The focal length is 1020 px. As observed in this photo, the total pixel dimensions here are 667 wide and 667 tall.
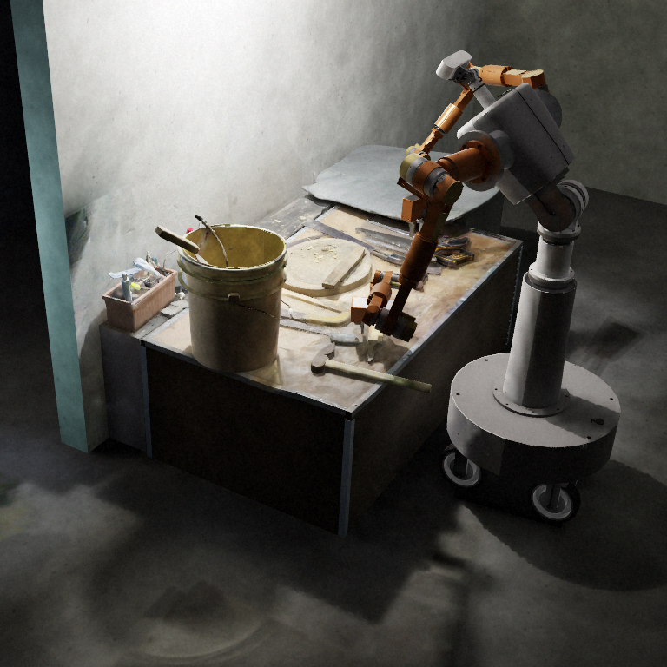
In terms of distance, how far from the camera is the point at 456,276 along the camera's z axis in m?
3.757

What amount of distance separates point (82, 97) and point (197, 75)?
1.885 ft

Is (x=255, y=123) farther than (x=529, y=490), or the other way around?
(x=255, y=123)

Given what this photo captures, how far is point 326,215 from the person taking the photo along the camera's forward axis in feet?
13.633

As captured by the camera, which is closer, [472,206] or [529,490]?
[529,490]

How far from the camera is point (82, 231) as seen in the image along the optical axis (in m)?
3.163

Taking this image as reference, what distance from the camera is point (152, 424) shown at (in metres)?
3.437

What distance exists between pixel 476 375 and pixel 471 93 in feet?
3.369

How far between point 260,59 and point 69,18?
104.5 centimetres

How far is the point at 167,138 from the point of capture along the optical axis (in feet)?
11.191

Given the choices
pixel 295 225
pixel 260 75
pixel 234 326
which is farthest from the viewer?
pixel 295 225

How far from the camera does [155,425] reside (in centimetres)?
343.4

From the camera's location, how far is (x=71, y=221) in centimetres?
310.3

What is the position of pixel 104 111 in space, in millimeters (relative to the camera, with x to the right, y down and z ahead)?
(-694, -673, 3094)

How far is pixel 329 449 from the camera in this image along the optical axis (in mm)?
3073

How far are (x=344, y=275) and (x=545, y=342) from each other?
0.821 m

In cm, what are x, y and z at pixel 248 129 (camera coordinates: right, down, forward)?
(-31.9, -76.8, 384.8)
